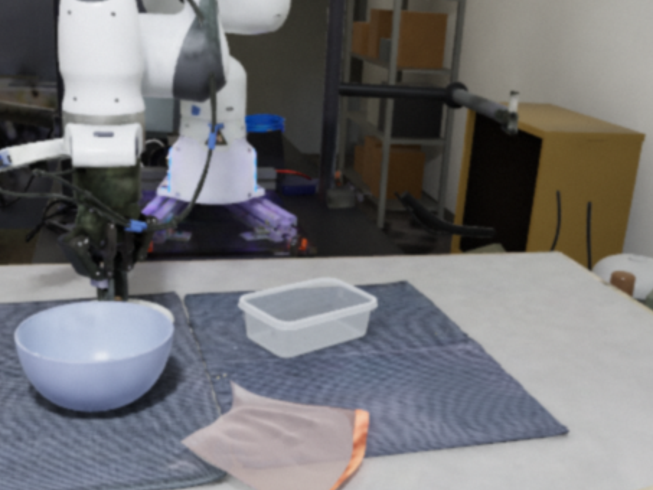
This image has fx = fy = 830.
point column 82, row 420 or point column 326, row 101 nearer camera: point column 82, row 420
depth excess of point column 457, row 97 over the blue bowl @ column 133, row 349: 30 in
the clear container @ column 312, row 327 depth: 37 in
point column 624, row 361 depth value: 39 in
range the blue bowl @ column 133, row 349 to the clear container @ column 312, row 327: 8 in
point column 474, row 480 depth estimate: 29 in
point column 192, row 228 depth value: 57 in
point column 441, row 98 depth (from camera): 66 in
